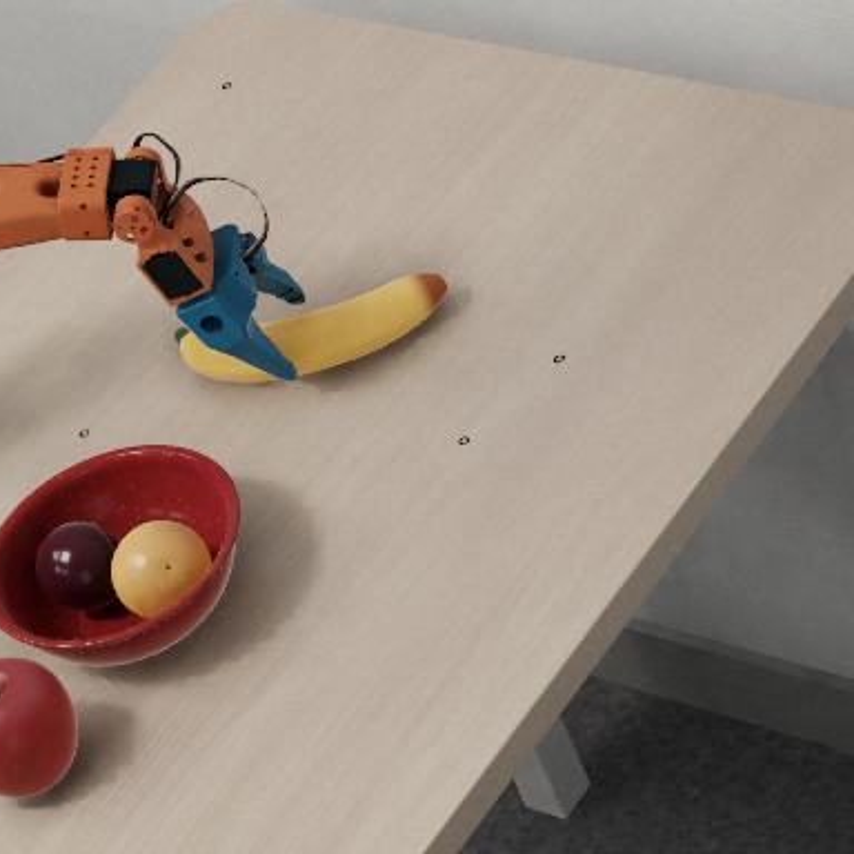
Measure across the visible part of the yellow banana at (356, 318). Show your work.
Physical size ≈ 3.4 cm
Edge pixels: (351, 300), (368, 353)
Size in pixels = √((368 − 351)² + (353 − 300)²) = 56 px
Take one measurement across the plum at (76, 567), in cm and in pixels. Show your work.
Physical size ≈ 5.2 cm
Edge pixels: (75, 609), (79, 522)
Size in pixels = √((79 − 75)² + (609 − 522)²) = 87 px
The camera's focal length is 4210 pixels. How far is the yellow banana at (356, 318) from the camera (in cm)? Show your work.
Distance from the camera = focal length × physical size / size in pixels = 4210 × 3.4 / 56 = 255.6 cm
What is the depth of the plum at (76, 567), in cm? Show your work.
Distance from the camera = focal length × physical size / size in pixels = 4210 × 5.2 / 87 = 251.6 cm
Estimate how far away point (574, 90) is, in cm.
274.3
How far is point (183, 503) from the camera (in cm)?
254.8
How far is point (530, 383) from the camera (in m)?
2.552
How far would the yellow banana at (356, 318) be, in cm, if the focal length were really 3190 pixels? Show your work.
Distance from the camera = focal length × physical size / size in pixels = 3190 × 3.4 / 56 = 193.7 cm
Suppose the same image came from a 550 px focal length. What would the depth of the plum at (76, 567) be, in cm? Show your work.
Distance from the camera = focal length × physical size / size in pixels = 550 × 5.2 / 87 = 32.9 cm
